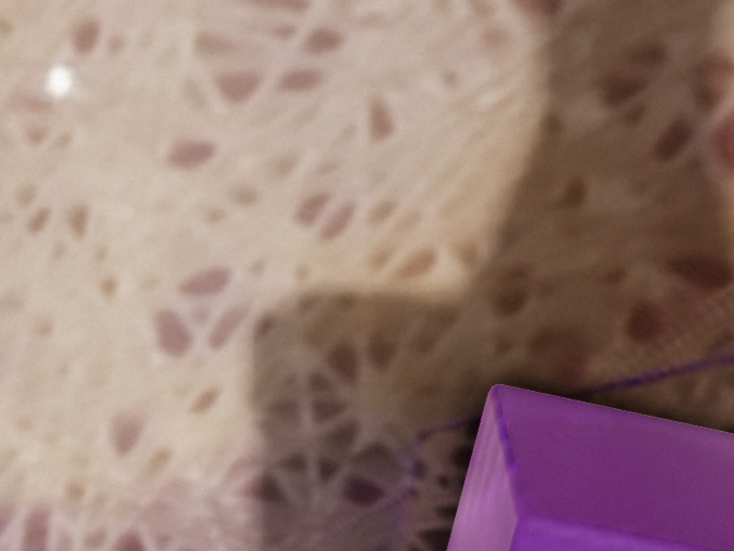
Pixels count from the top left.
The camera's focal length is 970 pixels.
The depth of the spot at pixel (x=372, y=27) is 14.9 centimeters.
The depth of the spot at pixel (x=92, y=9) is 14.9 centimeters.
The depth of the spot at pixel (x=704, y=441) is 15.5 centimeters.
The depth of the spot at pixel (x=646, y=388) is 16.3 centimeters.
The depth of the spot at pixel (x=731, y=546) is 12.2 centimeters.
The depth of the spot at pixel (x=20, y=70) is 15.2 centimeters.
